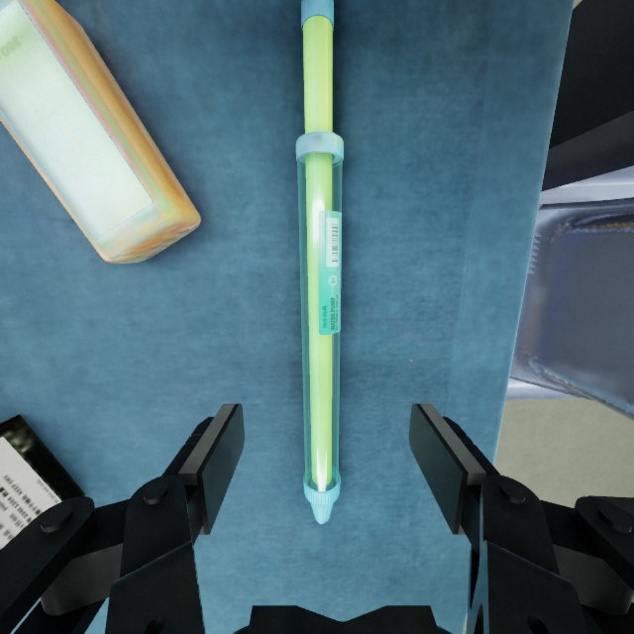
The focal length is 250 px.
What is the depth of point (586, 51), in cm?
25.7
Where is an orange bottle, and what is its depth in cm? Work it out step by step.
Position in the image: (90, 158)
Edge pixels: (28, 158), (125, 97)
Apparent size = sqrt((125 - 28)**2 + (158 - 97)**2) = 115 px
True size ~ 6.3 cm
Depth = focal length * true size / apparent size = 250 * 6.3 / 115 = 13.7 cm
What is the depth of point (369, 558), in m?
0.261
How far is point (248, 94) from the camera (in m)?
0.164
